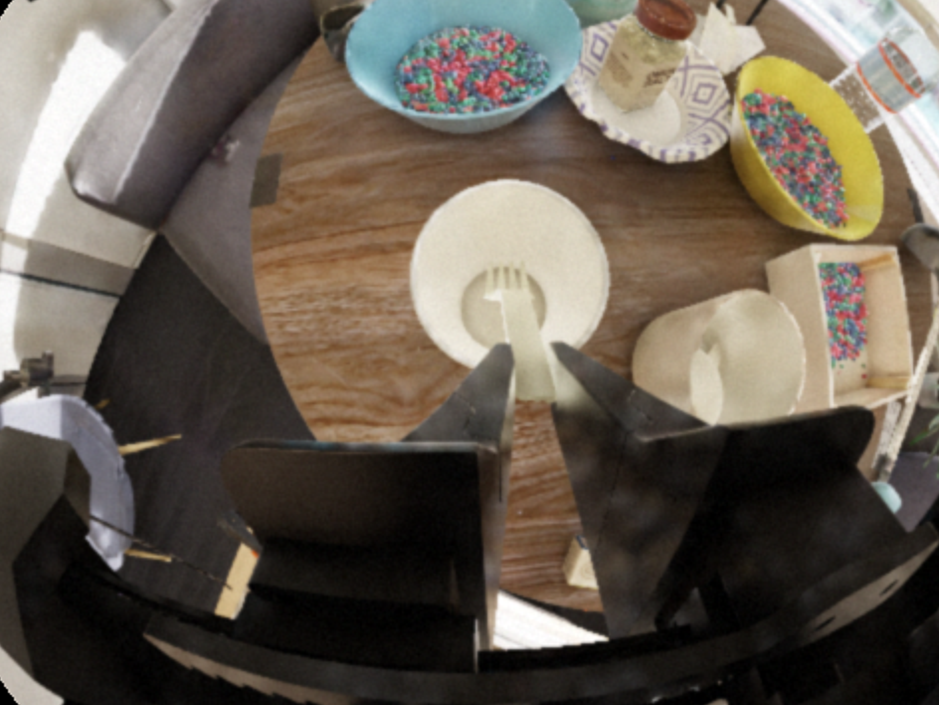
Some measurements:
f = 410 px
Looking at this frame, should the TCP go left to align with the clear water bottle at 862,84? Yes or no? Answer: No.
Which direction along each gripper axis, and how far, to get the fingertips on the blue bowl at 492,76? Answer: Left by 0.3 cm / up by 11.6 cm / forward by 23.9 cm.
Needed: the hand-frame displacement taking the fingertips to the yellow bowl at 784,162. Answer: Right by 24.9 cm / up by 7.5 cm / forward by 20.4 cm.
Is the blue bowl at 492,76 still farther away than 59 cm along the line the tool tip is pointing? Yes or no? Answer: No.
